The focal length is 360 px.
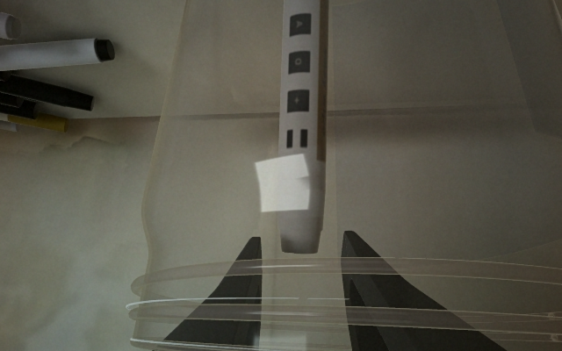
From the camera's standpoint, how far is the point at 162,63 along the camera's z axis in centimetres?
24.8

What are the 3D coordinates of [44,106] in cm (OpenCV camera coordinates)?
(-20.1, -5.8, 30.3)

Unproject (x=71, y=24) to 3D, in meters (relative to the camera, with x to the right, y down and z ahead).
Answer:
(-0.129, -0.093, 0.219)

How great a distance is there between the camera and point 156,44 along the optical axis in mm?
232

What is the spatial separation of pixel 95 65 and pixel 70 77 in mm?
29

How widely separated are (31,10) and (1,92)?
0.299 ft

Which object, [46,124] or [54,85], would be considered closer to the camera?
[54,85]

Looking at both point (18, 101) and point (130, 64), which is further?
point (18, 101)

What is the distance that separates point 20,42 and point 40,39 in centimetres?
1.6

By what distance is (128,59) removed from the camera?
9.66 inches

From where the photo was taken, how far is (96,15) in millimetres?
212

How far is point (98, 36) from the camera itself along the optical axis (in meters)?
0.23

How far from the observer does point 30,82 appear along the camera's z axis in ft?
0.86

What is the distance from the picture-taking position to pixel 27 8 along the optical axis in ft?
0.69

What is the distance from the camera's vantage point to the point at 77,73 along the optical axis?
0.857 feet

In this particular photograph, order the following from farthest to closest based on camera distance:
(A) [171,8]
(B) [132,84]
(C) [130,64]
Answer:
(B) [132,84], (C) [130,64], (A) [171,8]

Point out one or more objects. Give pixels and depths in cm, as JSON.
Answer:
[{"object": "black capped white marker", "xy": [33, 57], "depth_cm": 22.1}]

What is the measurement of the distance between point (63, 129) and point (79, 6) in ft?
0.45
